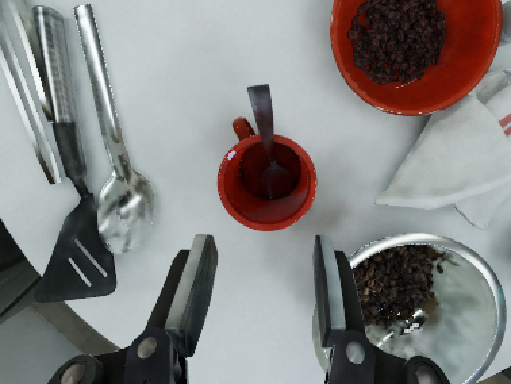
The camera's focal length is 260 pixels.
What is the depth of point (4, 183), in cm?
31.4
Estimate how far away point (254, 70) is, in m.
0.30
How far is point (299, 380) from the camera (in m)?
0.36
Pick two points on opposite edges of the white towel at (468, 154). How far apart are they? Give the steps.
Real span ≈ 13.1 cm
Edges: (429, 118), (510, 193)
Span in the image = sqrt((510 - 429)^2 + (193 - 118)^2) = 110 px
